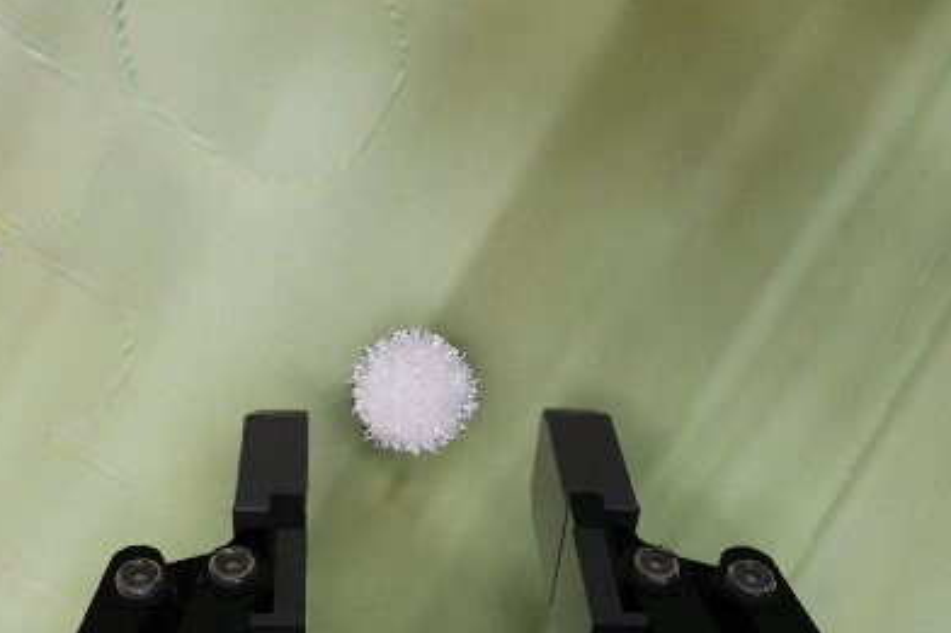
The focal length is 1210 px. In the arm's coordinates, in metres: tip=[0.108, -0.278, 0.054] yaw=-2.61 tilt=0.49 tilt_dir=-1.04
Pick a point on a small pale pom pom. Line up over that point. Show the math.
Small pale pom pom: pixel (396, 406)
Where the gripper would land: (415, 429)
Error right in the image ≈ -0.002 m
Error up in the image ≈ 0.004 m
Image right, in the arm's axes = (cos(yaw), sin(yaw)) = (cos(-2.61), sin(-2.61)) = (-0.862, -0.507)
Image up, in the arm's axes = (-sin(yaw), cos(yaw)) = (0.507, -0.862)
Move = error right × image right + error up × image up = -0.002 × (-0.862, -0.507) + 0.004 × (0.507, -0.862) = (0.004, -0.002) m
New position = tip + move = (0.108, -0.278) + (0.004, -0.002) = (0.112, -0.280) m
Distance to move = √(0.004² + (-0.002)²) = 0.004 m
Lined up before moving (within 0.02 m)? 0.004 < 0.02, so yes
